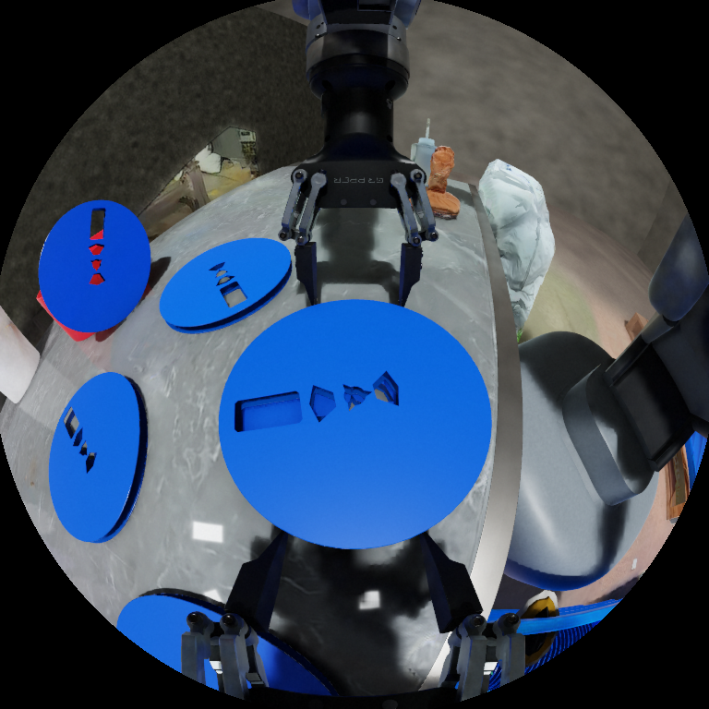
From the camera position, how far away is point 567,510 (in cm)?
22.8

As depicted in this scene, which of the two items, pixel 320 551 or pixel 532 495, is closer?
pixel 320 551

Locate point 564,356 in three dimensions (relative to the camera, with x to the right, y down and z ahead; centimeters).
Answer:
(44.5, 0.5, 40.0)

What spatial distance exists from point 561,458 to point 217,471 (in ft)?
1.492

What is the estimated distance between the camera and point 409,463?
124 millimetres

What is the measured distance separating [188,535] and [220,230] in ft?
1.512

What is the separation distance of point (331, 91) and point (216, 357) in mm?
230

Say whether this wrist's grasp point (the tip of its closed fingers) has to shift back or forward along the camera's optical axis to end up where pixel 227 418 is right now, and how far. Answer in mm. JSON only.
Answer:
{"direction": "forward", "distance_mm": 28}

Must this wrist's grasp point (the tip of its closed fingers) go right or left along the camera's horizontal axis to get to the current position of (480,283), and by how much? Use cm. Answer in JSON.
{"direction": "right", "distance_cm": 15.2}

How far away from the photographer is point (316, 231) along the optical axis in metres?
0.343

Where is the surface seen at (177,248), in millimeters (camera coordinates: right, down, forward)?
(-324, -194, 350)

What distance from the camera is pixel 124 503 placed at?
0.106 m

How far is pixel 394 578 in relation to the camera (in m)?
0.105

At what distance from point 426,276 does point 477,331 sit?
0.092 m

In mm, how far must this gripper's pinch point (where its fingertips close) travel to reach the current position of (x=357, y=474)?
33

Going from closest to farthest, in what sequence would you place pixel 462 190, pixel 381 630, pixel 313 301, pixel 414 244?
pixel 381 630, pixel 414 244, pixel 313 301, pixel 462 190

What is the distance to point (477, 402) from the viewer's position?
0.146 m

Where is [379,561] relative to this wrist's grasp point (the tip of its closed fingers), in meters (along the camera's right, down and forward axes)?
(0.016, 0.029, 0.001)

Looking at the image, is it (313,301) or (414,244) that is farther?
(313,301)

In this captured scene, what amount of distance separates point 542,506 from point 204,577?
409 mm

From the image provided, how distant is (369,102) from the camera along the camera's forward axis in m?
0.099

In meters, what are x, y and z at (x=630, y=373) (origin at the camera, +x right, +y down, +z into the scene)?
(0.444, 0.031, 0.224)

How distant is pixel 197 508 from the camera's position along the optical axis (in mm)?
125

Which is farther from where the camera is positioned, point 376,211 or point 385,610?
point 376,211

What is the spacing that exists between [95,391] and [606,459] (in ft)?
2.179

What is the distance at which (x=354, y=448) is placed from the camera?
0.429 ft

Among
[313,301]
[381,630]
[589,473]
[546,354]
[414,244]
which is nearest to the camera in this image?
[381,630]
